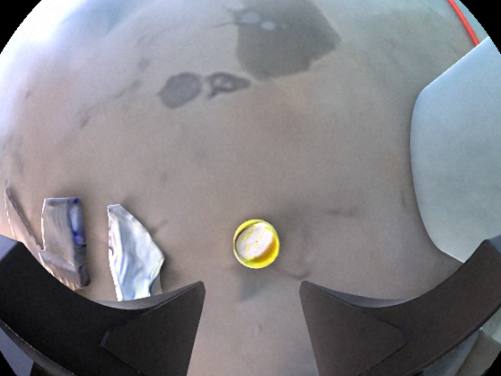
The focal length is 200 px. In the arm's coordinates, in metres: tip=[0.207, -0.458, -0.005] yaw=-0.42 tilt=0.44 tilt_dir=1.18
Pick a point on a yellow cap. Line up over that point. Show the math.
Yellow cap: pixel (258, 240)
Where the gripper would land: (252, 265)
Error right in the image ≈ 0.004 m
Error up in the image ≈ 0.018 m
Image right, in the arm's axes = (cos(yaw), sin(yaw)) = (cos(-0.42), sin(-0.42)) = (0.913, -0.408)
Image up, in the arm's axes = (-sin(yaw), cos(yaw)) = (0.408, 0.913)
Move = error right × image right + error up × image up = 0.004 × (0.913, -0.408) + 0.018 × (0.408, 0.913) = (0.011, 0.015) m
Goal = tip + move = (0.207, -0.458) + (0.011, 0.015) = (0.218, -0.443) m
Distance to move = √(0.011² + 0.015²) = 0.019 m
Already lined up (within 0.02 m)? 0.019 < 0.02, so yes
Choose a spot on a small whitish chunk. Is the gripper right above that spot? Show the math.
Small whitish chunk: pixel (132, 273)
Where the gripper would land: (252, 265)
Error right in the image ≈ -0.119 m
Error up in the image ≈ -0.019 m
Image right, in the arm's axes = (cos(yaw), sin(yaw)) = (cos(-0.42), sin(-0.42)) = (0.913, -0.408)
Image up, in the arm's axes = (-sin(yaw), cos(yaw)) = (0.408, 0.913)
Move = error right × image right + error up × image up = -0.119 × (0.913, -0.408) + (-0.019) × (0.408, 0.913) = (-0.116, 0.031) m
Goal = tip + move = (0.207, -0.458) + (-0.116, 0.031) = (0.091, -0.427) m
Distance to move = √((-0.116)² + 0.031²) = 0.120 m
Lined up (within 0.02 m)? 0.120 ≥ 0.02, so no
